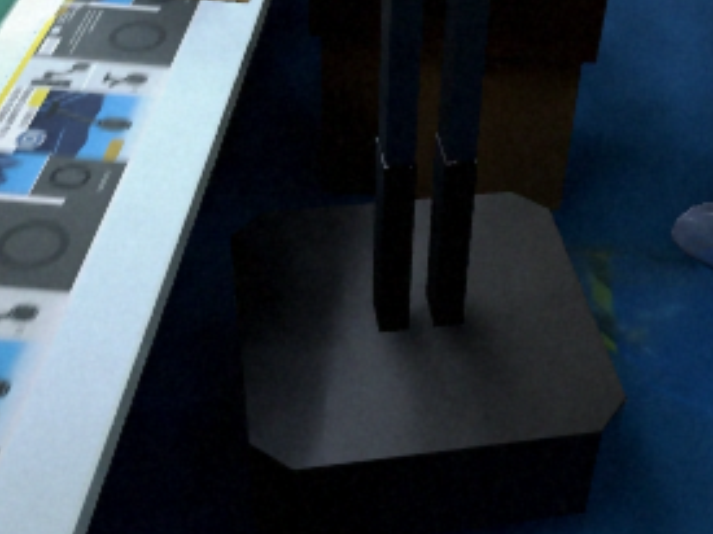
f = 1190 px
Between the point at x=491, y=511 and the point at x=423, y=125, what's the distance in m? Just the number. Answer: 0.91
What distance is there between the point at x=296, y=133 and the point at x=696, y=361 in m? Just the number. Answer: 1.10
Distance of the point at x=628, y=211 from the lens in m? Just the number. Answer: 2.65
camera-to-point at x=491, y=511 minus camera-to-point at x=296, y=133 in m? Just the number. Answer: -0.90
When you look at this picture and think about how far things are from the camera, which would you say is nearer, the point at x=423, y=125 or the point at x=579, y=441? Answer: point at x=579, y=441
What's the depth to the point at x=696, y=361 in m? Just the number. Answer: 2.31
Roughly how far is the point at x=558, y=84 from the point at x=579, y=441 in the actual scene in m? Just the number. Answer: 0.86
